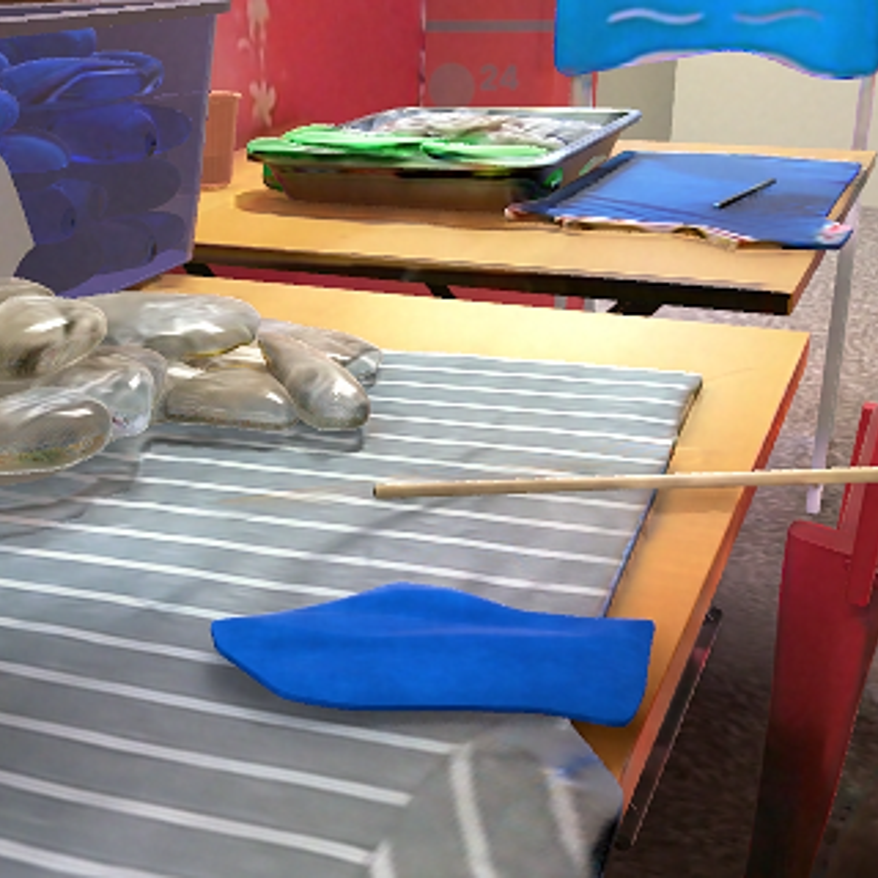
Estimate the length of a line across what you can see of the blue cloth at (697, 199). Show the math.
Actual span: about 21.2 cm
Opposite edges: (552, 194), (836, 204)
Span in pixels = sqrt((836 - 552)^2 + (204 - 194)^2) = 284 px
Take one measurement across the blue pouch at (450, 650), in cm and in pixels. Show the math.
Actual span: about 10.1 cm
Opposite edges: (211, 636), (649, 663)
Span in pixels = sqrt((649 - 211)^2 + (663 - 636)^2) = 439 px
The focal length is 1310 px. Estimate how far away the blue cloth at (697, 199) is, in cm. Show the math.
Distance = focal length * actual span / span in pixels = 1310 * 21.2 / 284 = 97.8 cm
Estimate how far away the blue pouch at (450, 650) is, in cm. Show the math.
Distance = focal length * actual span / span in pixels = 1310 * 10.1 / 439 = 30.1 cm
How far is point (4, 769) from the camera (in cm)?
27.7
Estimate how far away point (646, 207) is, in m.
1.002
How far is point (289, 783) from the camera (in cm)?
26.8
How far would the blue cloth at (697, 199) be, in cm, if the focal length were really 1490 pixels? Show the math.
Distance = focal length * actual span / span in pixels = 1490 * 21.2 / 284 = 111.2 cm
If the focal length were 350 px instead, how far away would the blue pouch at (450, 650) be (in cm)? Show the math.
Distance = focal length * actual span / span in pixels = 350 * 10.1 / 439 = 8.1 cm
